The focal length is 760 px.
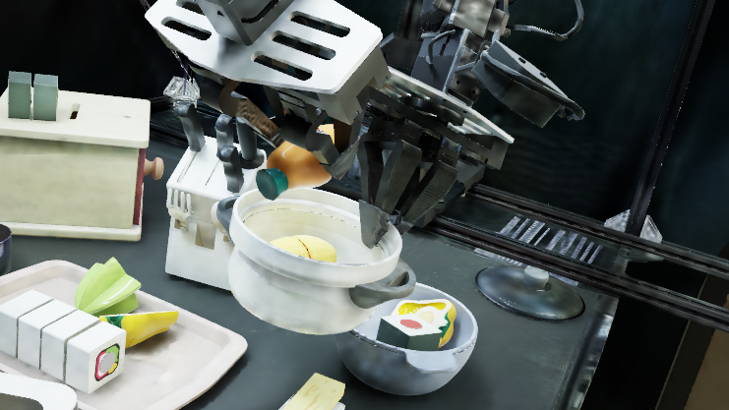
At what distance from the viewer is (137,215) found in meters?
0.786

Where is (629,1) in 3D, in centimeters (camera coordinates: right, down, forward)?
(33.6, -25.9, 96.5)

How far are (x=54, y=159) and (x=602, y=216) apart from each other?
72.9 centimetres

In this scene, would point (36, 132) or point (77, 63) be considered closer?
point (36, 132)

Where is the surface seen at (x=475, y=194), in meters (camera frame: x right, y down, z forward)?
(0.161, -0.016, 1.103)

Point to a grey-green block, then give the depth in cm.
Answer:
(43, 95), 72.4 cm

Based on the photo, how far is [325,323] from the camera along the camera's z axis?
1.607 feet

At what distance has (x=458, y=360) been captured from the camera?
23.37 inches

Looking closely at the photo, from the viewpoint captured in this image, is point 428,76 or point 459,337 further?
point 459,337

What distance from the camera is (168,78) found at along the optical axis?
1254 mm

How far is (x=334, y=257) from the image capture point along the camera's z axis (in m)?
0.554

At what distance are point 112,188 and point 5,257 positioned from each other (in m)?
0.127

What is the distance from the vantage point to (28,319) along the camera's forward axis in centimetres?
54.8

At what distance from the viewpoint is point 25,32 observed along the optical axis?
96.0 cm

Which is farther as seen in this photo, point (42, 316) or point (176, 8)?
point (42, 316)

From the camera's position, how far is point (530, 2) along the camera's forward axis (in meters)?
1.057

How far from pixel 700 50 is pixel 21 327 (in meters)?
0.843

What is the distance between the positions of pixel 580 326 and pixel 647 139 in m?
0.358
